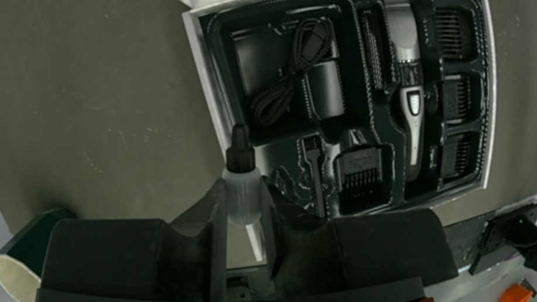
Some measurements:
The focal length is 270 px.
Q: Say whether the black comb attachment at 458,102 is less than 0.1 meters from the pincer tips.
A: no
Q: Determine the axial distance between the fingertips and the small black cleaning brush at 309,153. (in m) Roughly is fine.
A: 0.05 meters
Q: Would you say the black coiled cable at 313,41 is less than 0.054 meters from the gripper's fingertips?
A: no
